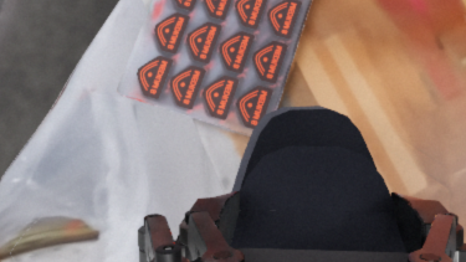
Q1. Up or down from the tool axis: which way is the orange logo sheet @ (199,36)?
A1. up

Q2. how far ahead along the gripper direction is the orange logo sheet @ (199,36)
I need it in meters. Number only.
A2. 0.211

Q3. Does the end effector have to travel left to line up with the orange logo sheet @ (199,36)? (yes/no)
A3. Yes.

